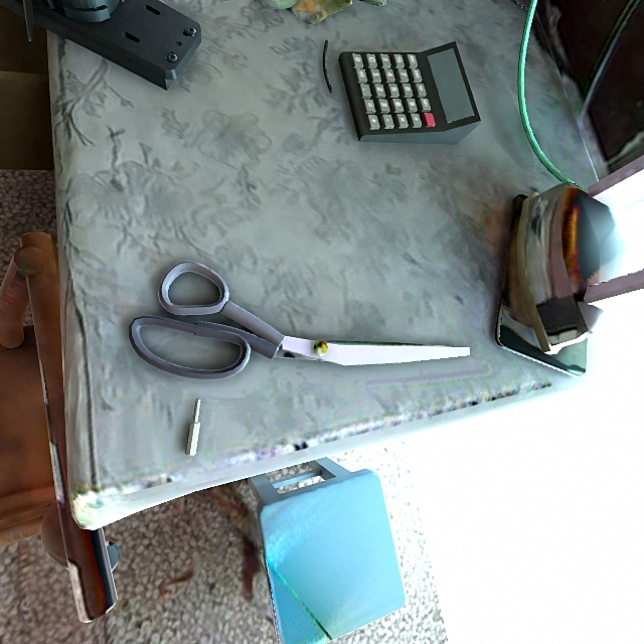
- the depth at the black calculator @ 405,94? (in centimeters)
- roughly 40.3 centimetres
- How far from the small off-white rod @ 189,443 is the iron rest plate @ 518,337? (in centimeters)
- roughly 35.3 centimetres
- The tailor shears @ 400,353 — depth? (in centimeters)
- roughly 33.6 centimetres
- am i right that the small off-white rod @ 189,443 is further from camera than the steam iron @ 564,222
(yes/no)
- no
